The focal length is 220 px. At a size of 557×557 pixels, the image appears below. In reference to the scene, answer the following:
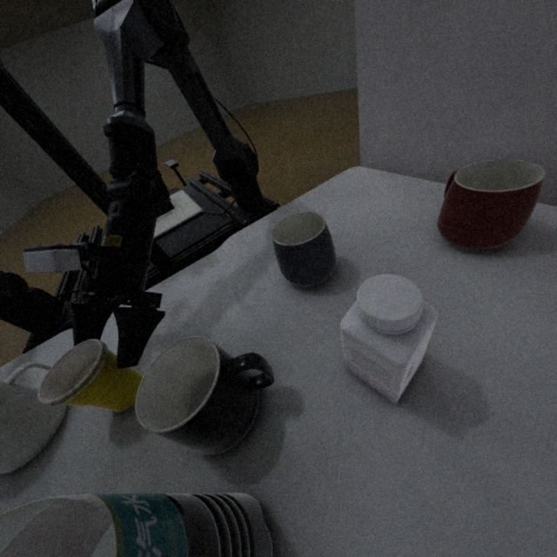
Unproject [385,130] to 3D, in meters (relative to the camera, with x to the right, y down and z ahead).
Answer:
(0.233, -0.320, 0.468)

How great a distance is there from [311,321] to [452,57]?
441 mm

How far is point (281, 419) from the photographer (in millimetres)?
228

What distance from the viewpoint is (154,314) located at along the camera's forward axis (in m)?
0.272

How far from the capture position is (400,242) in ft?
1.142

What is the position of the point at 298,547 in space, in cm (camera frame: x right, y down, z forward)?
(1.5, 20.7, 16.6)

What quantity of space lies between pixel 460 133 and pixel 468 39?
115 mm

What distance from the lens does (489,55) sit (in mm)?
287

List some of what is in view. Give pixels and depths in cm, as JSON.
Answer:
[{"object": "red cup", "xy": [505, 199], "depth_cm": 23.8}, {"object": "dark grey mug", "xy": [308, 235], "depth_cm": 36.4}, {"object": "black mug", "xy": [184, 407], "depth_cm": 25.3}, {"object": "paper cup", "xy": [67, 371], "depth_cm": 27.0}, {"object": "yellow paper cups", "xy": [120, 389], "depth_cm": 27.2}]

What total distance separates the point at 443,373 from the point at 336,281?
0.167 metres

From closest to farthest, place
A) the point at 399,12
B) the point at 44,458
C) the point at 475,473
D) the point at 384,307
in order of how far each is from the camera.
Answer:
the point at 384,307 → the point at 475,473 → the point at 44,458 → the point at 399,12

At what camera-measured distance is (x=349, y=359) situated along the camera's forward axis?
21.4cm

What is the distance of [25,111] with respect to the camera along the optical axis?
0.382 metres

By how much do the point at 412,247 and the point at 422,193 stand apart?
0.524ft

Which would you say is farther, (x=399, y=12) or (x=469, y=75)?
(x=399, y=12)

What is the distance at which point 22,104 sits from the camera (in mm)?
374

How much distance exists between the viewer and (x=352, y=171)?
568 mm

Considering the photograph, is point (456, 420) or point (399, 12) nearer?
point (456, 420)
